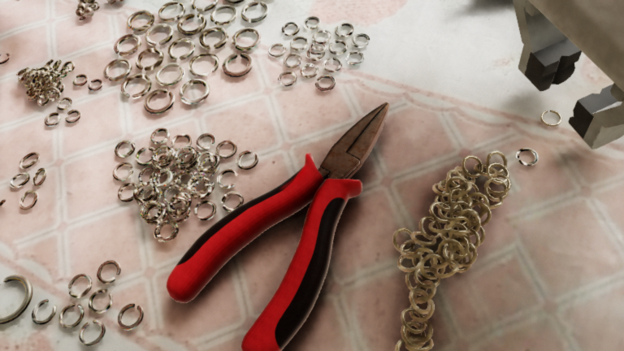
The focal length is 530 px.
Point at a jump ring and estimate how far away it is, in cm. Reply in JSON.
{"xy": [126, 73], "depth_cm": 27.9}
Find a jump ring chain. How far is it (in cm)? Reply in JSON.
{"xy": [461, 193], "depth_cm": 21.2}
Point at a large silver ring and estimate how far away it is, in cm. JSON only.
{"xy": [20, 279], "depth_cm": 22.2}
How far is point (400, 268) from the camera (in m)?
0.200
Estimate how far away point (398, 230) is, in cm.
20.9
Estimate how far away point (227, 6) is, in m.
0.296
